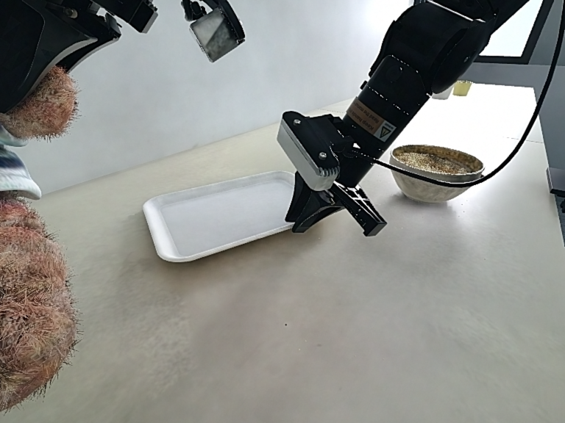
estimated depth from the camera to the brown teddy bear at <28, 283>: 138 mm
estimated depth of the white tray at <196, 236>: 362 mm
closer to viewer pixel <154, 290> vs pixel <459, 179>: pixel <154, 290>
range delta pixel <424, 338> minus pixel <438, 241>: -122 mm
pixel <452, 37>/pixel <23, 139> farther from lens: pixel <452, 37>
